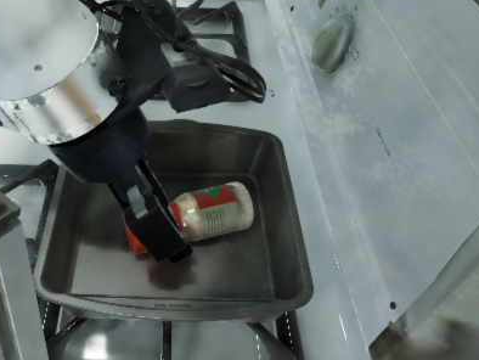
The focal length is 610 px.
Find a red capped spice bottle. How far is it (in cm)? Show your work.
Location: (207, 203)
Endpoints: (206, 188), (217, 235)
Apparent span = √((217 - 206)² + (235 - 188)²) = 48 px
Physical span ≈ 4.3 cm
Distance from the camera = focal length × physical span / apparent span = 610 × 4.3 / 48 = 54.6 cm
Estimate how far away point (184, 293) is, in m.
0.517
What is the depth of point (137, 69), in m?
0.429
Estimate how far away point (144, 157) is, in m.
0.525
